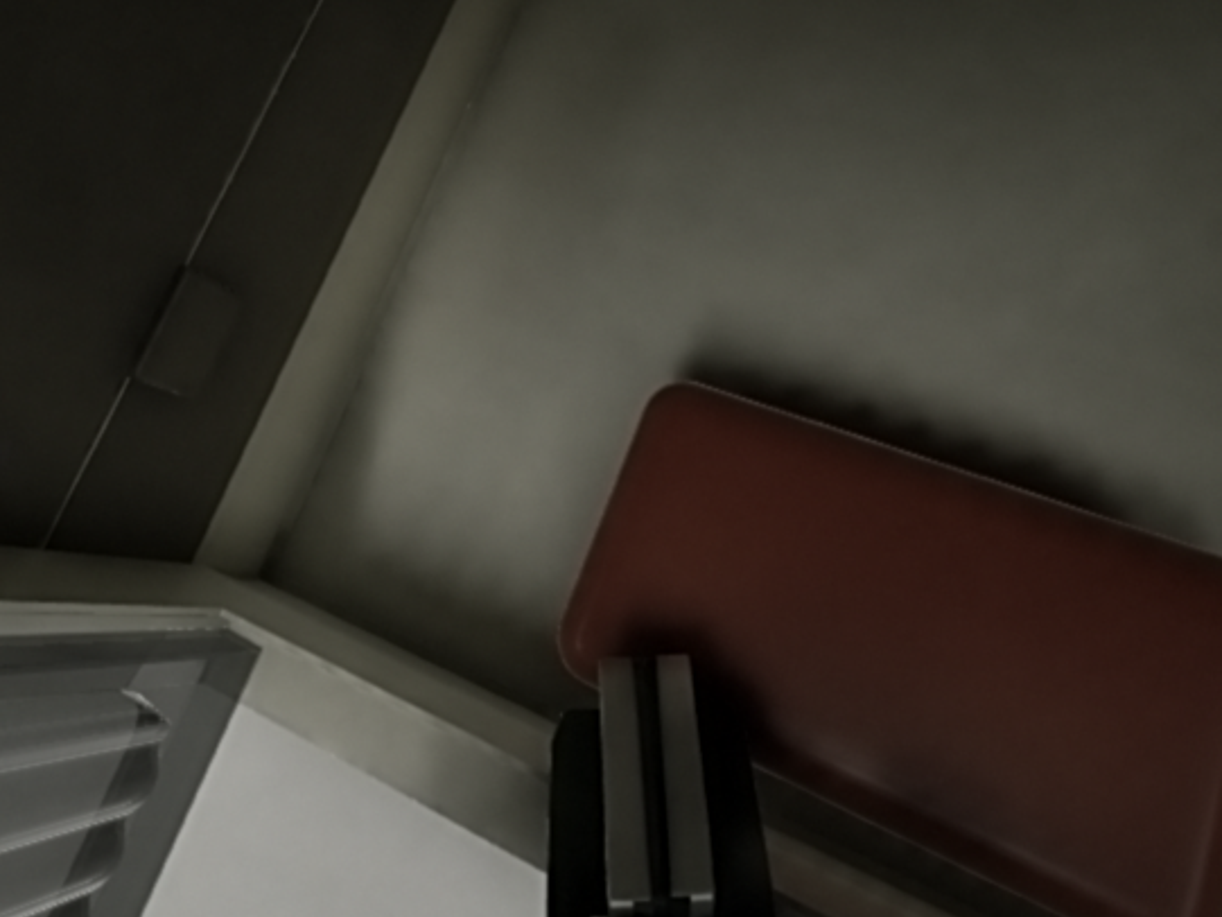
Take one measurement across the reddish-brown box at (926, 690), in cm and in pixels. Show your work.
True size ≈ 5.3 cm
Edges: (874, 825), (1007, 485)
Size in the image = √((1007 - 874)² + (825 - 485)²) = 365 px
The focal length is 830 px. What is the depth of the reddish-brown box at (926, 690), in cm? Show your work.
Depth = focal length × true size / size in the image = 830 × 5.3 / 365 = 12.1 cm
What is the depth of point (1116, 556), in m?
0.119
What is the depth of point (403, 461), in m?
0.193
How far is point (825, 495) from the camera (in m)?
0.132
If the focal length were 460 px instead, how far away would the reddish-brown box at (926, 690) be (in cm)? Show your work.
Depth = focal length × true size / size in the image = 460 × 5.3 / 365 = 6.7 cm
